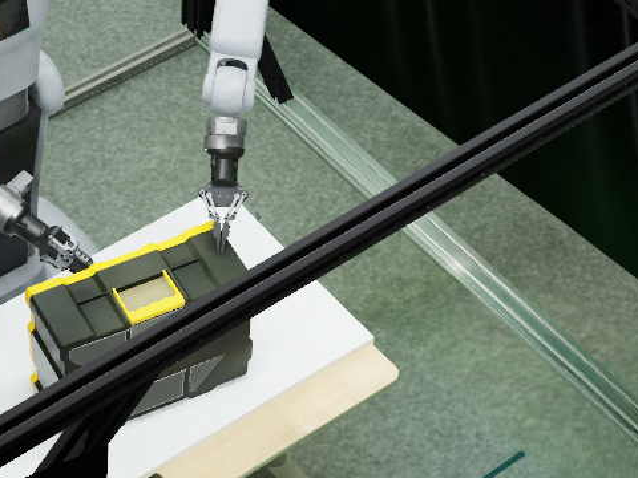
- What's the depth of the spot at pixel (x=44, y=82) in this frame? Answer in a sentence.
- Relative to the camera, the spot at pixel (x=44, y=82) sits at a depth of 465 centimetres.
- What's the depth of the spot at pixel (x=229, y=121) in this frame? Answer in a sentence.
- Relative to the camera, the spot at pixel (x=229, y=121) sits at a depth of 431 centimetres.
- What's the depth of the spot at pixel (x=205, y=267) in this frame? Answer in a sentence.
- Relative to the camera, the spot at pixel (x=205, y=267) sits at a depth of 437 centimetres.
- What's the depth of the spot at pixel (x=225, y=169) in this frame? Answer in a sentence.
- Relative to the camera, the spot at pixel (x=225, y=169) sits at a depth of 437 centimetres.
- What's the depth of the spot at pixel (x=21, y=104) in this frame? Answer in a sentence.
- Relative to the camera, the spot at pixel (x=21, y=104) sits at a depth of 462 centimetres.
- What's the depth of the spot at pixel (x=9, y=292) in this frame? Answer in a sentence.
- Relative to the camera, the spot at pixel (x=9, y=292) sits at a depth of 507 centimetres.
